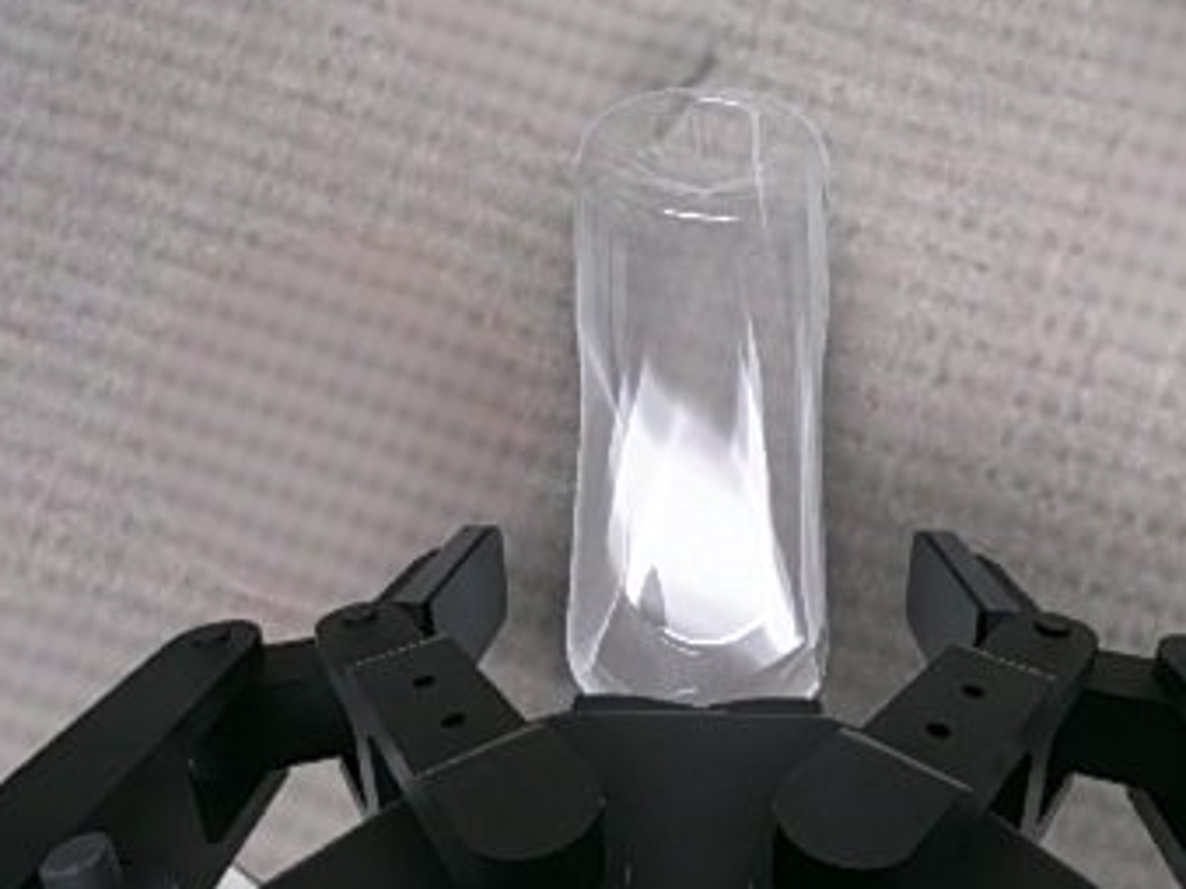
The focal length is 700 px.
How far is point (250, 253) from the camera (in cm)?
21.1
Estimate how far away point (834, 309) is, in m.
0.206
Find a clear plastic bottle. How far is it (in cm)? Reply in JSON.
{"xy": [704, 537], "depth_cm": 14.4}
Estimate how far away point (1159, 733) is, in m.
0.094
